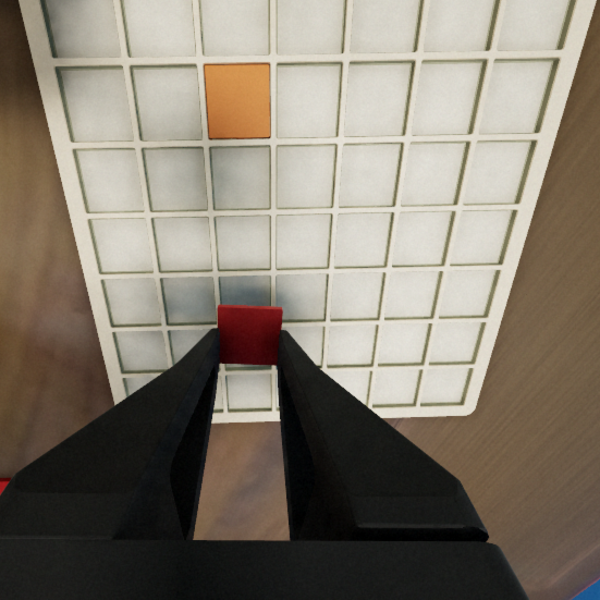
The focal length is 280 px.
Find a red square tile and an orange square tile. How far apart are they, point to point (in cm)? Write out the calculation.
Red square tile: at (253, 325), depth ≈ 11.2 cm
Orange square tile: at (228, 89), depth ≈ 11.4 cm
Offset across the image ≈ 9.6 cm
Depth offset = 11.4 − 11.2 = 0.2 cm
Straight-line distance = √(offset across the image² + depth offset²) = √(9.6² + 0.2²) = 9.6 cm
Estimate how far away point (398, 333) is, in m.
0.156
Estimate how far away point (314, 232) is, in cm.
13.7
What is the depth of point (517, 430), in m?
0.188
